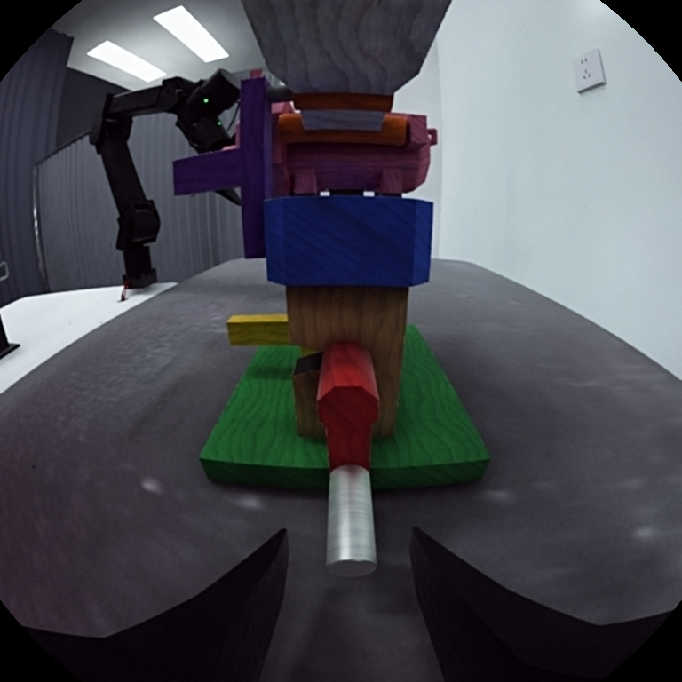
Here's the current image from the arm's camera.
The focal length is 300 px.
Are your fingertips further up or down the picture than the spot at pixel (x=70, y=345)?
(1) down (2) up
1
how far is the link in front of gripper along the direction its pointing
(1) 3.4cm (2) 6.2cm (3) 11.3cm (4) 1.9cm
4
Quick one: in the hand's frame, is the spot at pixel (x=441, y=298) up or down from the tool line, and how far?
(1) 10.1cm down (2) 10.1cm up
2
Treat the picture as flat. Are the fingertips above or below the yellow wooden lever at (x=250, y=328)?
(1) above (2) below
2
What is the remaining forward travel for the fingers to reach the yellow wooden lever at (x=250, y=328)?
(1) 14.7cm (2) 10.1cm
2
